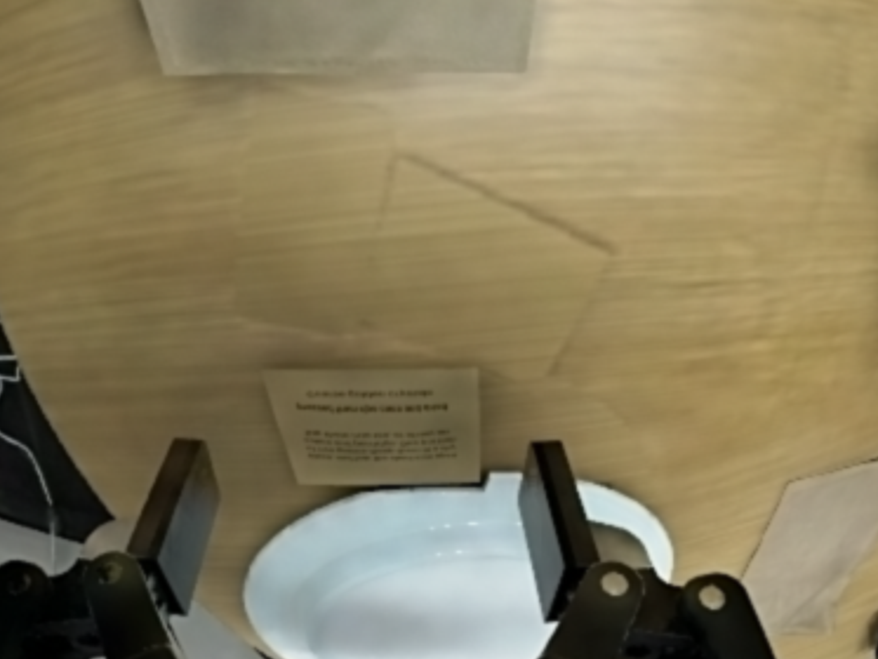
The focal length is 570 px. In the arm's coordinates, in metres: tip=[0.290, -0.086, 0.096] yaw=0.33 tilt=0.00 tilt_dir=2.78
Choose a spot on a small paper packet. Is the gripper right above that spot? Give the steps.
Small paper packet: pixel (415, 434)
Where the gripper would land: (371, 393)
Error right in the picture ≈ 0.013 m
Error up in the picture ≈ -0.014 m
Picture right, in the arm's axes = (cos(yaw), sin(yaw)) = (cos(0.33), sin(0.33)) = (0.946, 0.324)
Picture up, in the arm's axes = (-sin(yaw), cos(yaw)) = (-0.324, 0.946)
Move = error right * picture right + error up * picture up = 0.013 * (0.946, 0.324) + (-0.014) * (-0.324, 0.946) = (0.017, -0.009) m
Target = tip + move = (0.290, -0.086) + (0.017, -0.009) = (0.307, -0.095) m
Length of the move = sqrt(0.017^2 + (-0.009)^2) = 0.019 m
Lined up (within 0.02 m)? 0.019 < 0.02, so yes
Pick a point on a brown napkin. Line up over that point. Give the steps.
Brown napkin: pixel (794, 547)
Where the gripper would land: (371, 393)
Error right in the picture ≈ 0.203 m
Error up in the picture ≈ -0.104 m
Picture right, in the arm's axes = (cos(yaw), sin(yaw)) = (cos(0.33), sin(0.33)) = (0.946, 0.324)
Picture up, in the arm's axes = (-sin(yaw), cos(yaw)) = (-0.324, 0.946)
Move = error right * picture right + error up * picture up = 0.203 * (0.946, 0.324) + (-0.104) * (-0.324, 0.946) = (0.226, -0.033) m
Target = tip + move = (0.290, -0.086) + (0.226, -0.033) = (0.516, -0.119) m
Length of the move = sqrt(0.226^2 + (-0.033)^2) = 0.228 m
Lined up already (within 0.02 m)? 0.228 >= 0.02, so no
